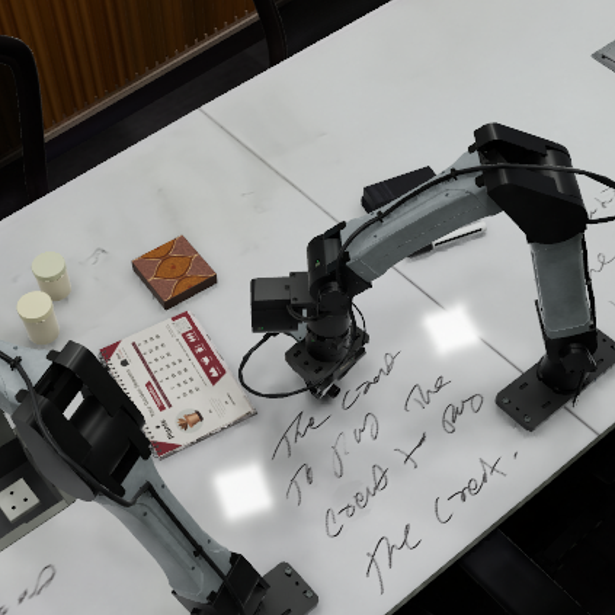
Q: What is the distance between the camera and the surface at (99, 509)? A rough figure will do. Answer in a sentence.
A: Seen from the camera, the surface at (99, 509) lies at a depth of 117 centimetres.
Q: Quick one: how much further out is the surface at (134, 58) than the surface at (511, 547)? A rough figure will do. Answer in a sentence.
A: Taking the surface at (511, 547) as the reference, the surface at (134, 58) is farther away by 146 centimetres.
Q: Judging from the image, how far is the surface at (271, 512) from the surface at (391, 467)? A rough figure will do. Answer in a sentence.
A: In the real scene, the surface at (271, 512) and the surface at (391, 467) are separated by 18 centimetres, point to point.
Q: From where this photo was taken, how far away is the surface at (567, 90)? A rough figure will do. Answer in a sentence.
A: The estimated depth of the surface at (567, 90) from the camera is 171 centimetres.
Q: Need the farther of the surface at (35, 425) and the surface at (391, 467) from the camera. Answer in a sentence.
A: Of the pair the surface at (35, 425) and the surface at (391, 467), the one farther out is the surface at (391, 467).
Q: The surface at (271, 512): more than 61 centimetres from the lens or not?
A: yes
